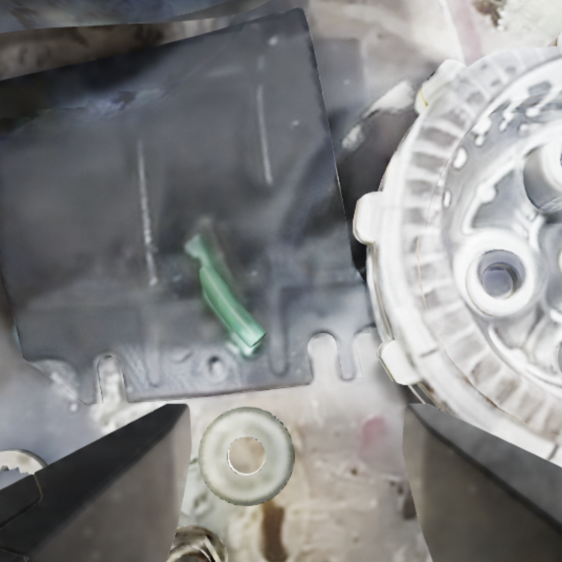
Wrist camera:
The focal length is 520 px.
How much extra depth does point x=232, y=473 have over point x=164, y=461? Point x=232, y=473 is 7.7 cm farther back.
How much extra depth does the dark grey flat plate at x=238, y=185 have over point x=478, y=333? The dark grey flat plate at x=238, y=185 is 3.0 cm farther back.
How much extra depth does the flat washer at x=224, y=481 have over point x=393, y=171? The flat washer at x=224, y=481 is 2.1 cm farther back.
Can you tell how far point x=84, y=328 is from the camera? Close to 15.7 cm.
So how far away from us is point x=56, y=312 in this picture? 15.6 cm or so.
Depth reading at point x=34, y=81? Somewhere near 16.2 cm.
